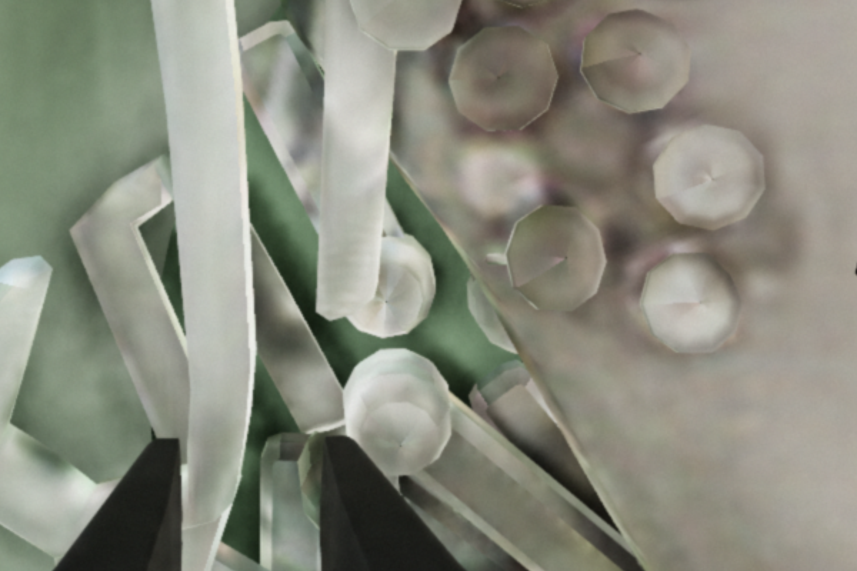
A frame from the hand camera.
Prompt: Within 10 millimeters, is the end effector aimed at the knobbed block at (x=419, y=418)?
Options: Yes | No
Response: No

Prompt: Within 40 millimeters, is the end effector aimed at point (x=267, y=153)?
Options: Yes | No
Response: Yes

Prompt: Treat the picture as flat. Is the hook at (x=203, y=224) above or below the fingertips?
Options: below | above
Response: above

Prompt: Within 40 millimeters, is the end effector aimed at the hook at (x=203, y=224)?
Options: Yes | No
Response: Yes

